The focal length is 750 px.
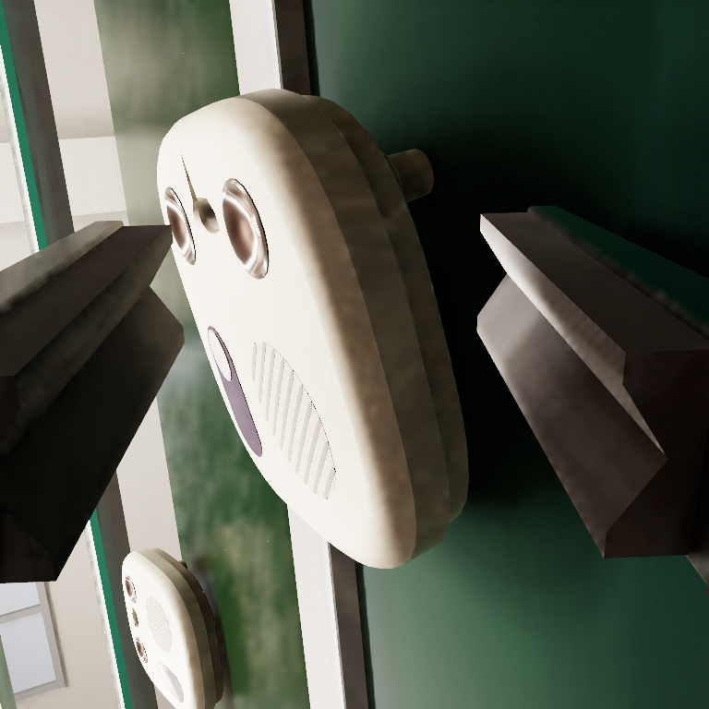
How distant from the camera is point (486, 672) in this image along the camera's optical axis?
180mm

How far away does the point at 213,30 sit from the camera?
259 millimetres

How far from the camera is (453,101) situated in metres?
0.150

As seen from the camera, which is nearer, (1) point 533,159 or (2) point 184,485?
(1) point 533,159

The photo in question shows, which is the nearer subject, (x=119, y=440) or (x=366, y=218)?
(x=119, y=440)

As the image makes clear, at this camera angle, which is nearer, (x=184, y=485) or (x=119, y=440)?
(x=119, y=440)

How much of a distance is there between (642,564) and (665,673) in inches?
0.72

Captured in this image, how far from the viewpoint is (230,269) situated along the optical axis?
16.3 centimetres

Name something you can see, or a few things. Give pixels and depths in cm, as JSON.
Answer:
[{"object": "cream rounded-square casing", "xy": [366, 454], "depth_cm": 13.8}]

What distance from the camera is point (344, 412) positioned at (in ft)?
0.452

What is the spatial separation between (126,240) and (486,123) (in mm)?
73

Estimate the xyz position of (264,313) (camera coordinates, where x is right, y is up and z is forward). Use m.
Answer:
(-0.018, 0.008, 0.154)

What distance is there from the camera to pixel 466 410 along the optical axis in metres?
0.167

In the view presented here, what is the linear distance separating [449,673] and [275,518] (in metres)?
0.118

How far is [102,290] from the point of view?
8.0cm

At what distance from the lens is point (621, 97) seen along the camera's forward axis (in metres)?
0.110

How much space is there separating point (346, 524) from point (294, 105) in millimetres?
86

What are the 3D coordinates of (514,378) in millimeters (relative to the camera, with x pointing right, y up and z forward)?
(21, -3, 97)
